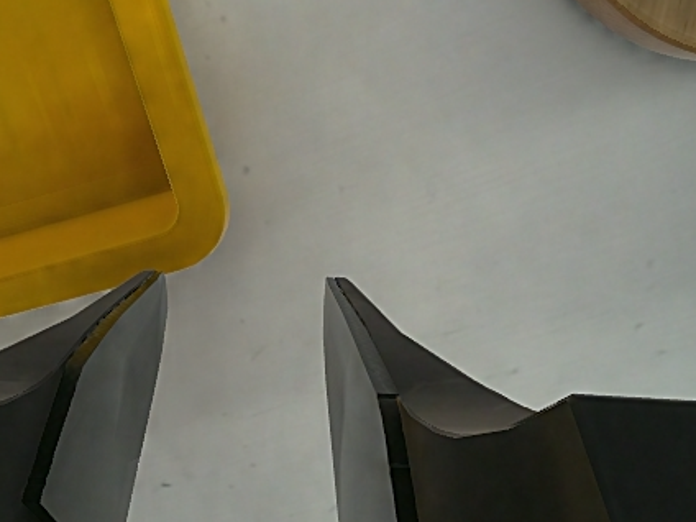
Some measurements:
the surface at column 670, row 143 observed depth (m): 0.246
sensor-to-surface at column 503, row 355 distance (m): 0.265
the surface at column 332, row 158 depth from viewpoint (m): 0.231
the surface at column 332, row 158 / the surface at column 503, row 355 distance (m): 0.108
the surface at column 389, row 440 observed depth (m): 0.076
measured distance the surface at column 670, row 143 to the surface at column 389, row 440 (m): 0.211
